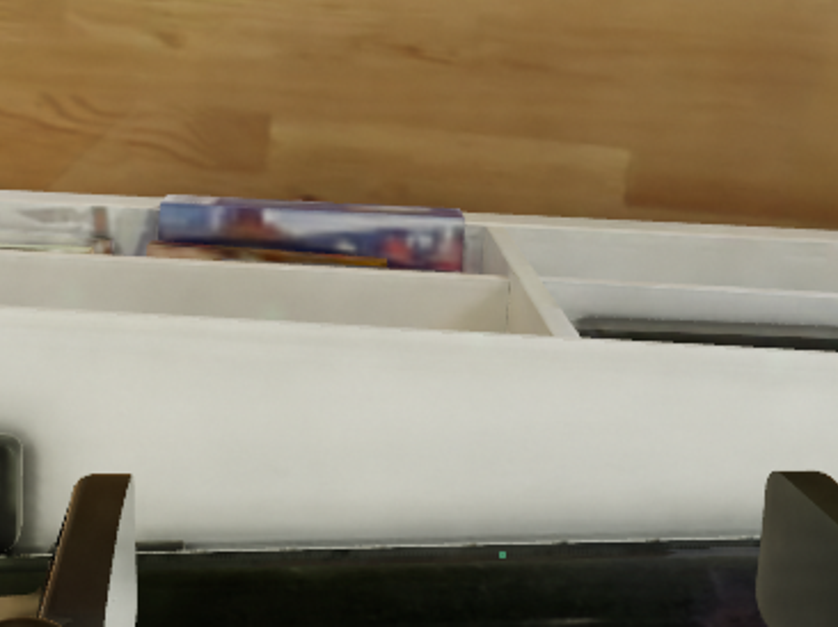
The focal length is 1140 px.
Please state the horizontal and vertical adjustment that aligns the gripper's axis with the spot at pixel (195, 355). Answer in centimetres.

5.0 cm to the left; 11.0 cm down

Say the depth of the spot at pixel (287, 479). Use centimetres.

roughly 55.0 cm

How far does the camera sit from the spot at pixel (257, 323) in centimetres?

roughly 54.7 cm

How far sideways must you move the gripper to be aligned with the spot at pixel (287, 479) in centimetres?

0.6 cm to the left

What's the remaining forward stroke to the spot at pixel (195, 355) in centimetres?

roughly 36.0 cm

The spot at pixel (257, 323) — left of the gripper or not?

yes

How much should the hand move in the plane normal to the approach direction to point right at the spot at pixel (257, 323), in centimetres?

2.0 cm to the left; 9.6 cm down

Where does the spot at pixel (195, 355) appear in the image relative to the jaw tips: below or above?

above

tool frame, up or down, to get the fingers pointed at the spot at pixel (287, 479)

down

